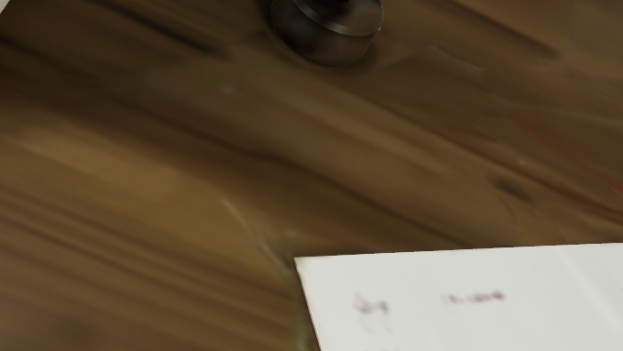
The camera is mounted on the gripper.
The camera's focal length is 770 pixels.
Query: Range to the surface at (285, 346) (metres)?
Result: 0.209
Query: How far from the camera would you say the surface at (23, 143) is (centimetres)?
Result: 21.1
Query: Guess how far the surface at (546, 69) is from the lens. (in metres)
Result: 0.347
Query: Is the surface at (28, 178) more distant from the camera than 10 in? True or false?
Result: False
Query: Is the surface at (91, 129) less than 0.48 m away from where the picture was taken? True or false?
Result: True
